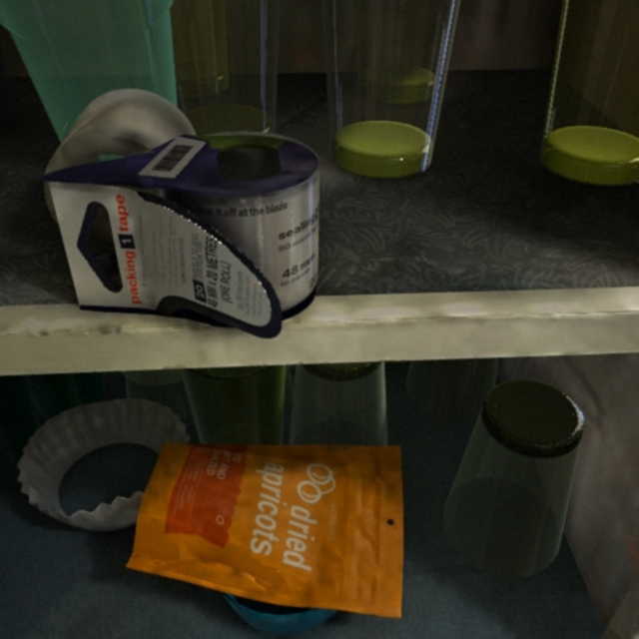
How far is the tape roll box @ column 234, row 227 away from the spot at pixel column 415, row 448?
41.1 centimetres
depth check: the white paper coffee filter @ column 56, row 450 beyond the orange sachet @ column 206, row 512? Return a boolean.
true
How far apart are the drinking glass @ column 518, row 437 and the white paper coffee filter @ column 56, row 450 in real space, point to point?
38.5 centimetres
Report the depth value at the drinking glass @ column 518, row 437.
41.6 centimetres
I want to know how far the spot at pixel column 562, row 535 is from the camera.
50.8 centimetres
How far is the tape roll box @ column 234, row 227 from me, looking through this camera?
21.2 centimetres
